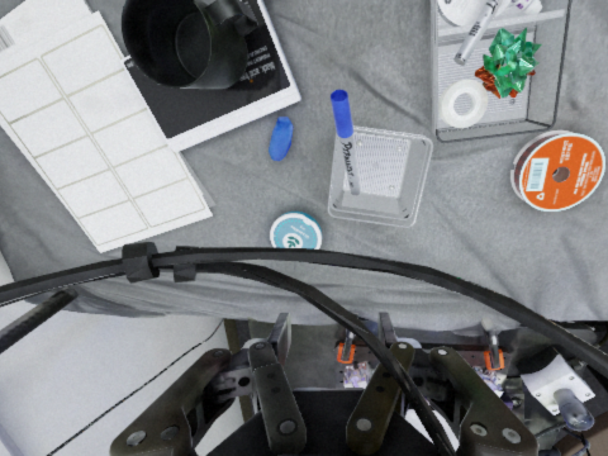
- jaw alignment to the black mug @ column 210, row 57: left 11.2 cm, up 20.0 cm
- fingertips → the red ribbon spool @ column 532, row 180: 33.4 cm
- sideways move to the green gift bow @ column 504, row 41: right 17.9 cm
- the spot at pixel column 104, row 50 offset from fingertips: left 29.5 cm, up 24.9 cm, forward 23.1 cm
